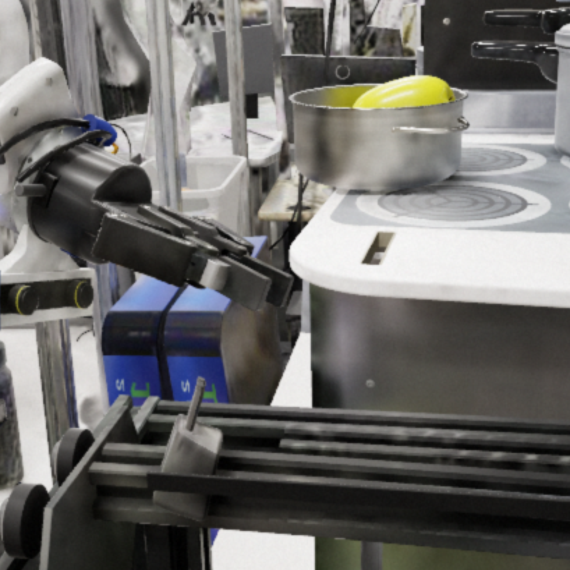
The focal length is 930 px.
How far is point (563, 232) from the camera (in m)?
0.507
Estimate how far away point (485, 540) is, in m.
0.299
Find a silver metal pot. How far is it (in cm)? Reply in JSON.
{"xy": [414, 160], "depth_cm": 59.4}
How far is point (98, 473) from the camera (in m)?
0.316
